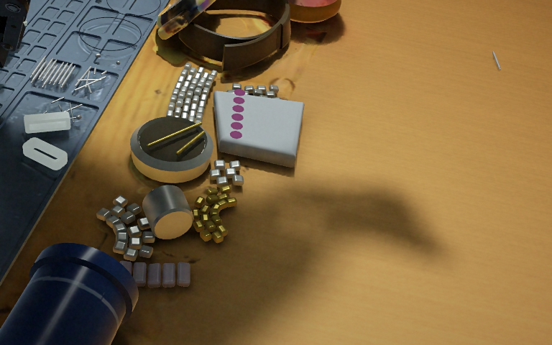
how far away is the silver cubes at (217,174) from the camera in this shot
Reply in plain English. Looks like 33.3 centimeters.
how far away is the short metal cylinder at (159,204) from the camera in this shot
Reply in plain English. Looks like 29.5 centimeters.
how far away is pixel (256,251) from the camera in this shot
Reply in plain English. Looks like 30.8 centimeters.
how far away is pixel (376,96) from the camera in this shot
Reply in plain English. Looks like 40.4 centimeters.
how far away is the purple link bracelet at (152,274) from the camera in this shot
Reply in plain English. Looks like 28.6 centimeters.
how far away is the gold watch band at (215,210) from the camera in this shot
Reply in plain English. Looks like 31.4 centimeters.
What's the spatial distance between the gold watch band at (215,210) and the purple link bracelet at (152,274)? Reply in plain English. ~4.3 centimeters
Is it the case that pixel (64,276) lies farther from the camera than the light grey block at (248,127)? no
